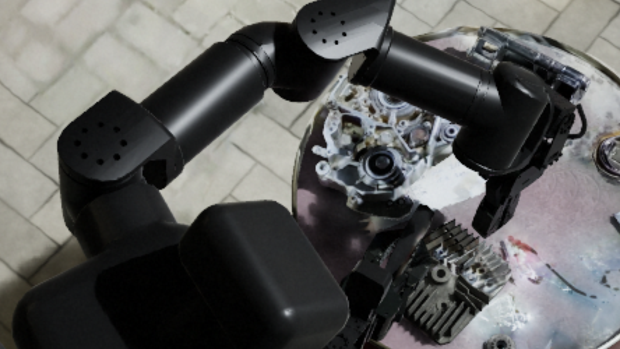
For pixel x=421, y=95 versus pixel x=126, y=212, the deeper object is pixel x=421, y=95.
The distance from pixel x=421, y=105 to pixel x=123, y=244 is 0.45 m.
The camera's distance to pixel x=305, y=60 comes out to 1.43 m.
